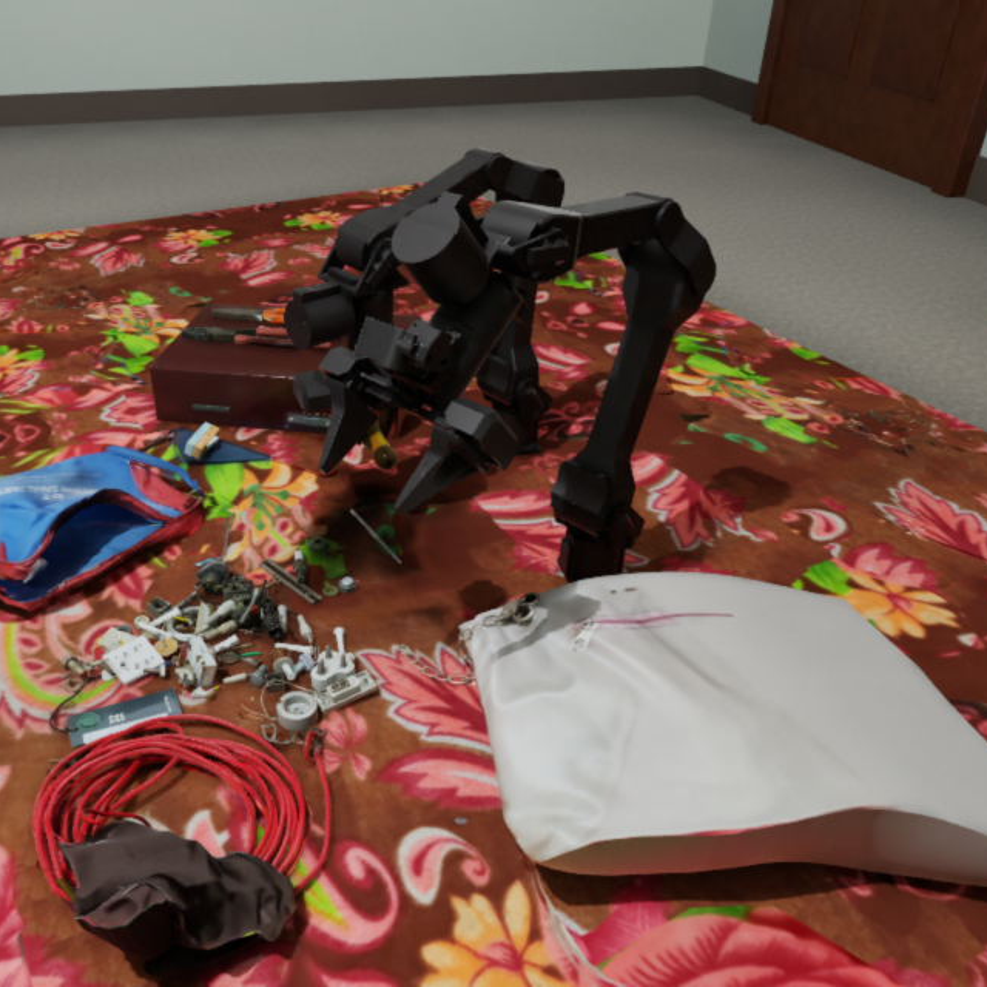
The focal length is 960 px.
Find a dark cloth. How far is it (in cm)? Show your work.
Pixel: (204, 916)
Endpoints: (75, 880), (277, 936)
Span in pixels = √((277 − 75)² + (936 − 880)²) = 210 px
True span ≈ 15.6 cm
Distance from the camera = focal length × true span / span in pixels = 960 × 15.6 / 210 = 71.3 cm
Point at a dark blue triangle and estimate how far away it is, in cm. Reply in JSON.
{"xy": [232, 451], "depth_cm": 138.6}
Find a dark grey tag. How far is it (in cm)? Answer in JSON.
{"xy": [134, 713], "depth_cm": 94.9}
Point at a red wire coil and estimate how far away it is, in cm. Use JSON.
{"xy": [188, 748], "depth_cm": 89.1}
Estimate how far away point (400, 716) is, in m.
0.944
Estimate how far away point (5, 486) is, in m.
1.144
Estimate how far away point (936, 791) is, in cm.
72.5
